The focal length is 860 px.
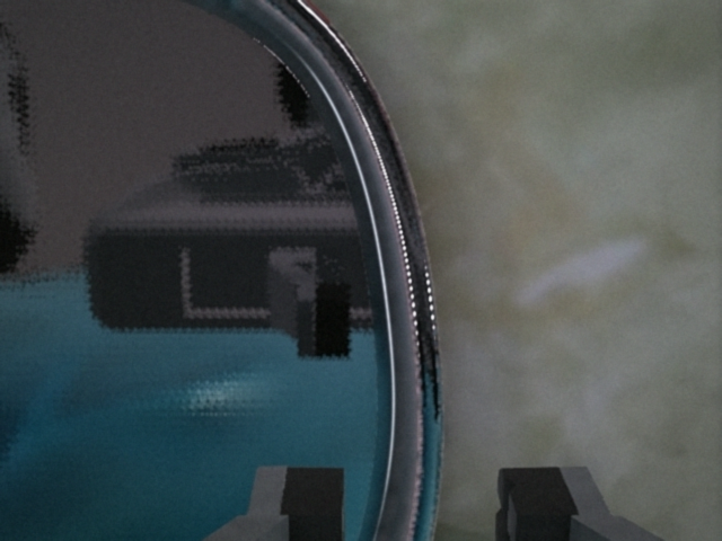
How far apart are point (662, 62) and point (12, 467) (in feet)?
0.541

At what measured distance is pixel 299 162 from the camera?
17.5cm

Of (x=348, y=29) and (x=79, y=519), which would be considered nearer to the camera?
(x=348, y=29)

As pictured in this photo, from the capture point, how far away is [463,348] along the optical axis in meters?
0.189

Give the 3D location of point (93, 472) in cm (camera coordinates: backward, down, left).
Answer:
(-19.5, 4.6, 6.1)

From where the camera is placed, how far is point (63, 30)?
0.550 ft

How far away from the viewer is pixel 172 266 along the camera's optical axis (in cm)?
18.1

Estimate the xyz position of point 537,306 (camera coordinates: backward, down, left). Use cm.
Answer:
(-18.6, 0.8, -3.8)

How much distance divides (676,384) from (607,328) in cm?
2.1

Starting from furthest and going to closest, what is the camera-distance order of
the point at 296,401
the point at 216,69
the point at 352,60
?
the point at 296,401, the point at 216,69, the point at 352,60

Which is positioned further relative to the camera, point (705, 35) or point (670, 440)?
point (670, 440)

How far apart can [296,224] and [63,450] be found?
0.074 meters

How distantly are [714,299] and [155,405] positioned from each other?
12.4cm

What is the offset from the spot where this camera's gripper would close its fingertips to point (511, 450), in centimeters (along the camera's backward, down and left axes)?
(-4.6, 0.1, -2.4)

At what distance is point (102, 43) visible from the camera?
0.168m

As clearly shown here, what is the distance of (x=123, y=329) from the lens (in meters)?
0.185

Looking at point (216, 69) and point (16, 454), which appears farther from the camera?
point (16, 454)

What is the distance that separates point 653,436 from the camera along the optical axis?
19.5cm

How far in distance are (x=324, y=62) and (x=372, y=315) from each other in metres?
0.057

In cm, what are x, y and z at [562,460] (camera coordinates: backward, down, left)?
(-19.7, 4.3, -4.6)

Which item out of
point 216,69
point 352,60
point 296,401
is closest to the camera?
point 352,60

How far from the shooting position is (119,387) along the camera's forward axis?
18.9cm

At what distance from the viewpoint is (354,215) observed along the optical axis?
178mm

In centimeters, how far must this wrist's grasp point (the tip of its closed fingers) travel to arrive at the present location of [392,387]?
4.1

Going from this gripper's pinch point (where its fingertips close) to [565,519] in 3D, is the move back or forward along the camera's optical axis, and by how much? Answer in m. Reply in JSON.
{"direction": "back", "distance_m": 0.020}

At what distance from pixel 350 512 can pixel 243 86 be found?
0.098m

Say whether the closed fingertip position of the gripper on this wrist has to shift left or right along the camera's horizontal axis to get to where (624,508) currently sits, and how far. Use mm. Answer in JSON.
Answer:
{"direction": "right", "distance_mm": 51}
